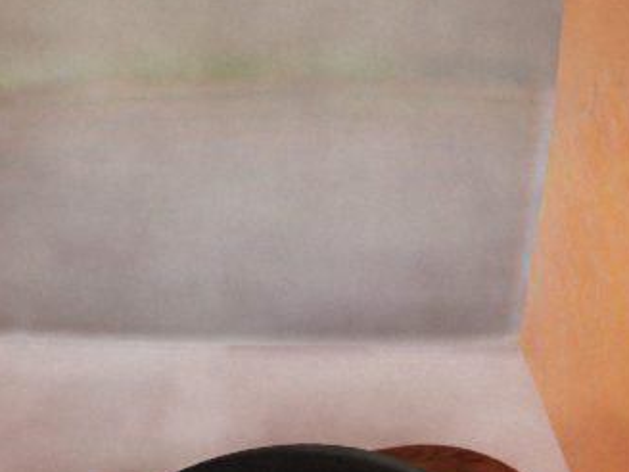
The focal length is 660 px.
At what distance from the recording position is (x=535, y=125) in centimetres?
30.4

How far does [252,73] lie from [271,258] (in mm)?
96

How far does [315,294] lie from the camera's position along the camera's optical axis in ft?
1.14

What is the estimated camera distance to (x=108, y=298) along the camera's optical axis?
0.35 meters

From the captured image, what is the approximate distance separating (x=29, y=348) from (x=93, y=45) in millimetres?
173

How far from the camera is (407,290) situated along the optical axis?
345 mm

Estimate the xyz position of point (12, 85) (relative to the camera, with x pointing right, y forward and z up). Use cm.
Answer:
(-15.0, 29.8, 7.5)

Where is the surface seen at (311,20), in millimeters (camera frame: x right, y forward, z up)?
(-2, 285, 97)

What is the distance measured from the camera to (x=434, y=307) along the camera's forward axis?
350 mm

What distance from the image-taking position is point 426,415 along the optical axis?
11.82 inches

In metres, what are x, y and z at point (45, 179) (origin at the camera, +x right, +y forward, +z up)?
(-0.139, 0.320, 0.030)

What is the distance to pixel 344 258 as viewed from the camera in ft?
1.11

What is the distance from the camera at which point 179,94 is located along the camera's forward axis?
0.986ft

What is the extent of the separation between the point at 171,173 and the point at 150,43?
6.5cm

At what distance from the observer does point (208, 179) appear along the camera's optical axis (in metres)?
0.32
